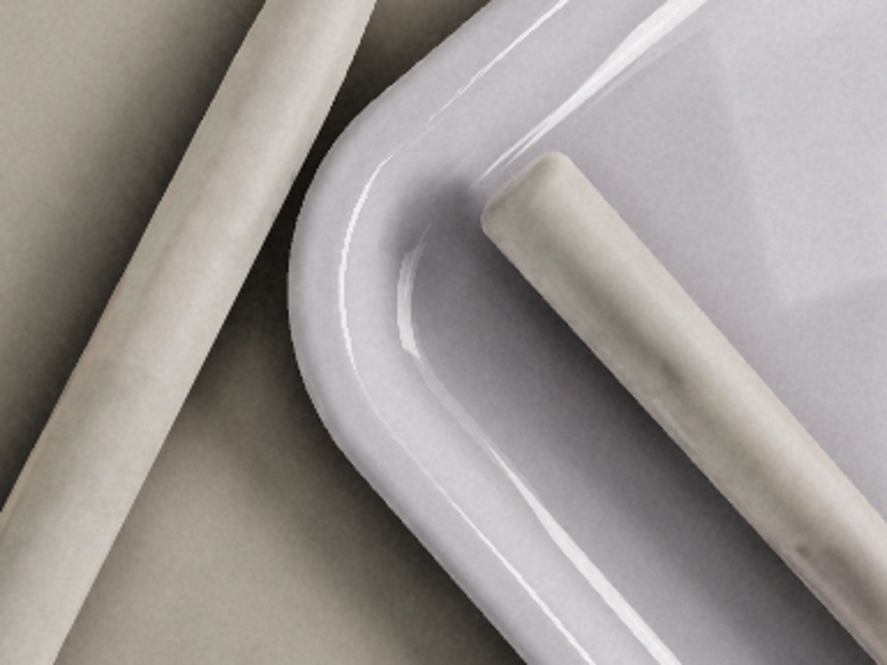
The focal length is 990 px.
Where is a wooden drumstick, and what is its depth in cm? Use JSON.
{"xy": [821, 499], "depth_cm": 13.8}
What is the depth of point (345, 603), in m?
0.142
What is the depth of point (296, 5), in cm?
12.6
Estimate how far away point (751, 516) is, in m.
0.143
